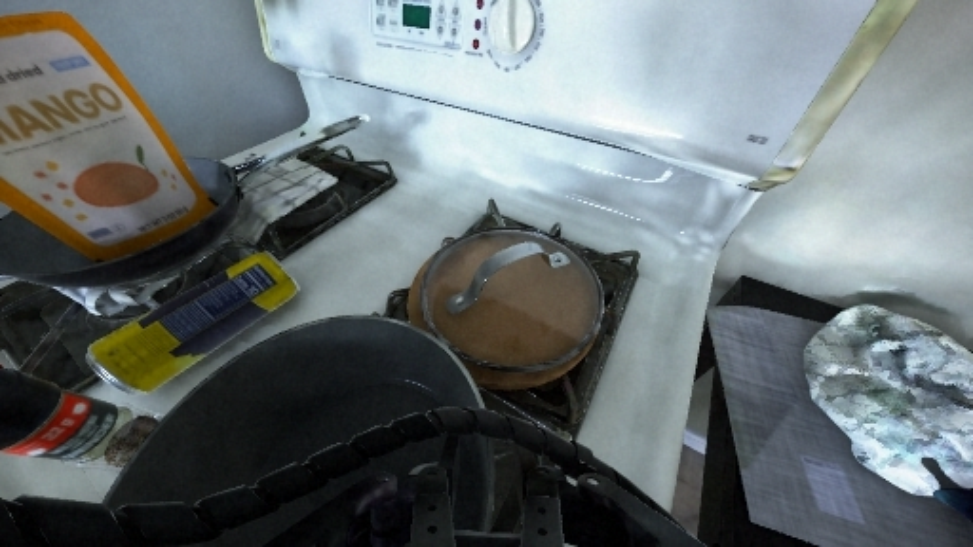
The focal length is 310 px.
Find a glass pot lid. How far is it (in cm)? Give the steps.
Pixel: (531, 310)
Opposite edges: (420, 299), (603, 299)
Size in pixels = 603 − 420 = 183 px
Real size ≈ 16.3 cm
Depth = focal length × real size ÷ size in pixels = 310 × 16.3 ÷ 183 = 27.6 cm
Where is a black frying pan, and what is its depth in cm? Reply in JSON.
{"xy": [18, 244], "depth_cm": 30.6}
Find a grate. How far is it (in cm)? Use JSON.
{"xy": [44, 348], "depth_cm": 26.8}
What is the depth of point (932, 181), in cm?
40.3
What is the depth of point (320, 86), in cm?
57.8
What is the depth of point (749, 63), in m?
0.254
